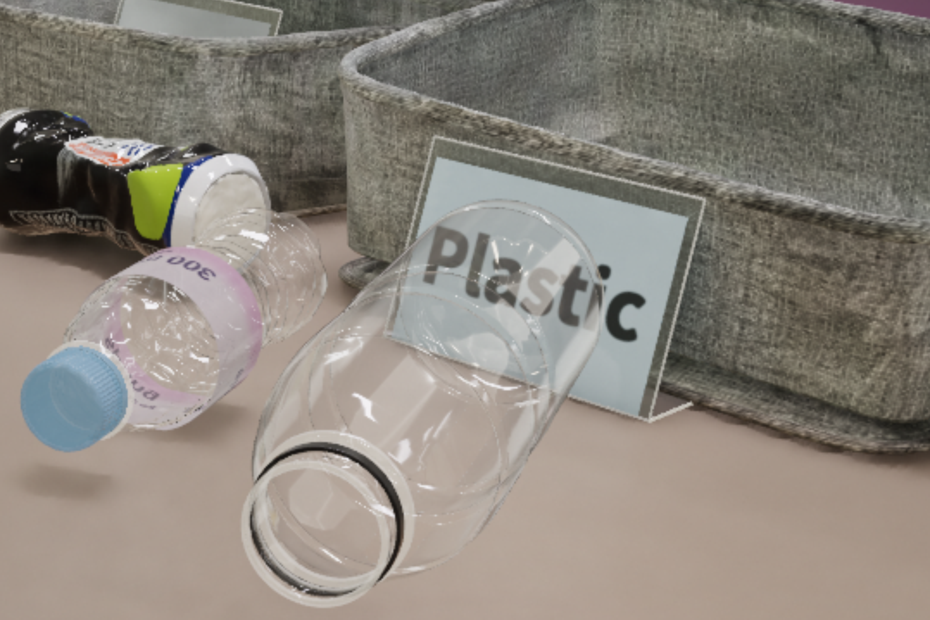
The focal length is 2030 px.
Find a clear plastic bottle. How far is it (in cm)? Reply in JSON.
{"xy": [449, 417], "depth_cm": 53.9}
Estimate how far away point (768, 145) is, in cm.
93.9
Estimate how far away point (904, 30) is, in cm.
87.7
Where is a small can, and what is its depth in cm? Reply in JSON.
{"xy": [9, 159], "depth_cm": 86.4}
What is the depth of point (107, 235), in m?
0.856
